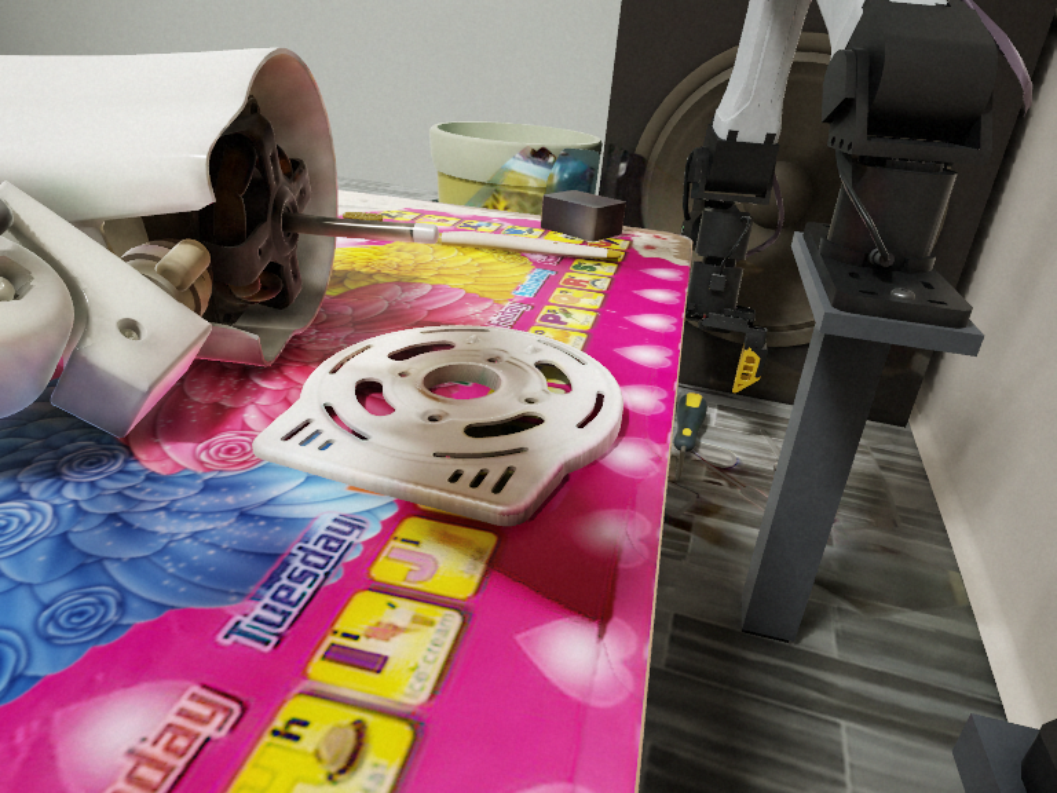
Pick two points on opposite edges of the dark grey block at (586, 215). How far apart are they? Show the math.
Actual span ≈ 6.2 cm
Edges: (542, 206), (623, 224)
Span in the image = sqrt((623 - 542)^2 + (224 - 206)^2) = 83 px
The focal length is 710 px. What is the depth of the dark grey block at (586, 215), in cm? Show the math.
Distance = focal length * actual span / span in the image = 710 * 6.2 / 83 = 53.0 cm
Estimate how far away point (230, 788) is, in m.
0.128
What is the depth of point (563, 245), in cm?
46.2
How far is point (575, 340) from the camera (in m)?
0.336
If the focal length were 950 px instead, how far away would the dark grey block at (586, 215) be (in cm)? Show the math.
Distance = focal length * actual span / span in the image = 950 * 6.2 / 83 = 71.0 cm
